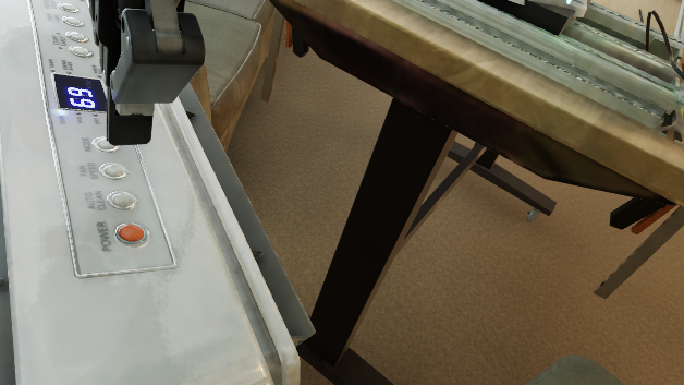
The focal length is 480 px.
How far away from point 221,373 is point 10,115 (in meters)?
0.200

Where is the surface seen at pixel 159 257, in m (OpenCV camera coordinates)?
(-0.094, 0.034, 0.248)

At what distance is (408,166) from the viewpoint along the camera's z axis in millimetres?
676

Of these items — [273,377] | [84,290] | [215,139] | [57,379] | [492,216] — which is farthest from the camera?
[492,216]

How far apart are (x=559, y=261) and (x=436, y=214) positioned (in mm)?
441

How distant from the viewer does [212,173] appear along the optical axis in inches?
13.07

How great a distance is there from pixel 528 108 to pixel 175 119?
0.355m

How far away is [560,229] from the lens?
1787 millimetres

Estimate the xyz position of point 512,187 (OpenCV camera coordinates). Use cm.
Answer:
(60.4, -2.0, 172.6)

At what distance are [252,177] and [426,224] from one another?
0.596m

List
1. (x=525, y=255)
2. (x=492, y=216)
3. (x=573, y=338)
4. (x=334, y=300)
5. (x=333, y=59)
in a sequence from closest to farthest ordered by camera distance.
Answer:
(x=333, y=59) → (x=334, y=300) → (x=573, y=338) → (x=525, y=255) → (x=492, y=216)

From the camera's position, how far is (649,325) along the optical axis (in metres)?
1.534

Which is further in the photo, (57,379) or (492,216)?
(492,216)

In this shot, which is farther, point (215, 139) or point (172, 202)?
point (215, 139)

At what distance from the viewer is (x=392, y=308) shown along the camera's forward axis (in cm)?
132.0

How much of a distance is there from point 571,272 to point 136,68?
5.587ft

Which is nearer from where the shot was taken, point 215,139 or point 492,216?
point 215,139

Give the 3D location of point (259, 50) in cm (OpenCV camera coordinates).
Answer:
(-23.4, -40.3, 136.4)

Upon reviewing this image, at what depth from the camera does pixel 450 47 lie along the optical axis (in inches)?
21.20

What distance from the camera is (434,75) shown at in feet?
1.840

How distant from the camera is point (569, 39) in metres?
0.528

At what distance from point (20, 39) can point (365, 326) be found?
41.82 inches

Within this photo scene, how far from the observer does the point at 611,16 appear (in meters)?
0.647
